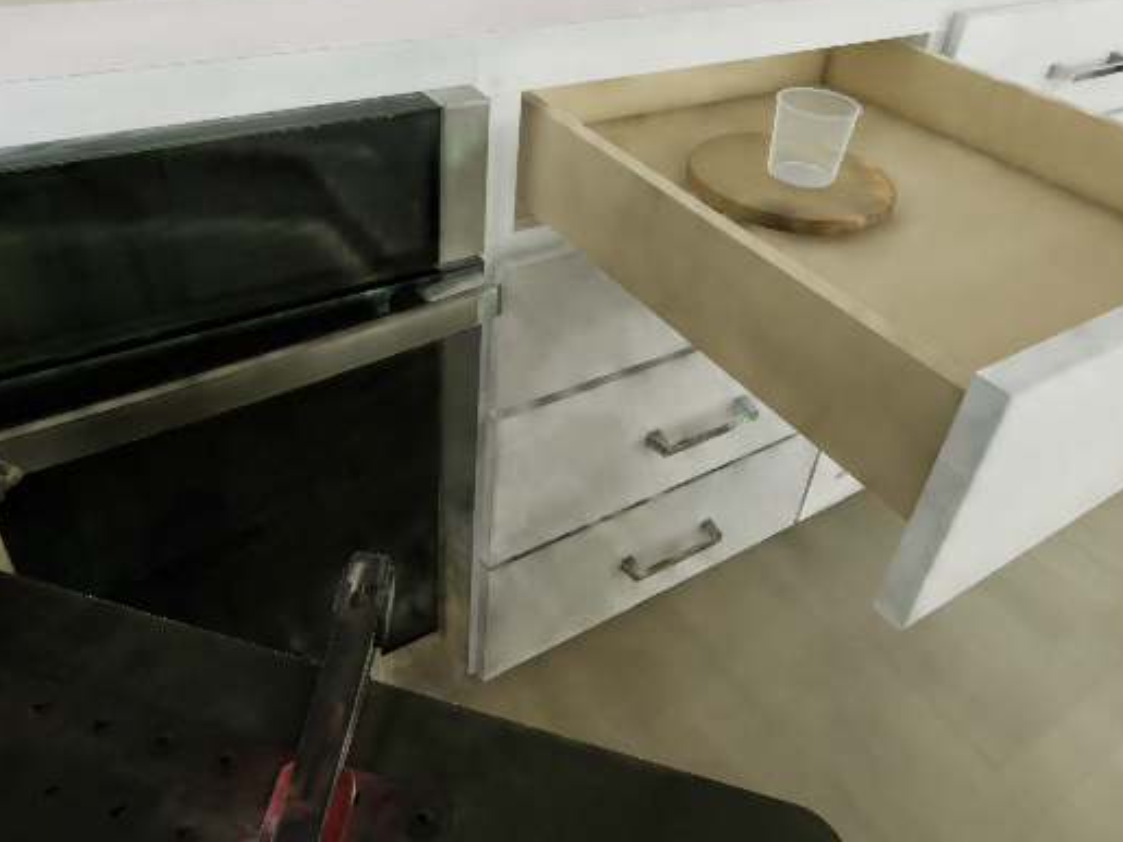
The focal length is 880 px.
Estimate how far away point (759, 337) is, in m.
0.533
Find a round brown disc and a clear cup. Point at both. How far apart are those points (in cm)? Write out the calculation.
Round brown disc: pixel (742, 188), depth ≈ 72.2 cm
Clear cup: pixel (820, 123), depth ≈ 69.7 cm
Offset in the image plane ≈ 7.5 cm
Depth offset = 72.2 - 69.7 = 2.5 cm
Total distance = √(offset in the image plane² + depth offset²) = √(7.5² + 2.5²) = 7.9 cm
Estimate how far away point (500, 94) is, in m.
0.666
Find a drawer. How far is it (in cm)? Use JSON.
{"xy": [727, 500], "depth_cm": 115.9}
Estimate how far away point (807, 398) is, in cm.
51.1
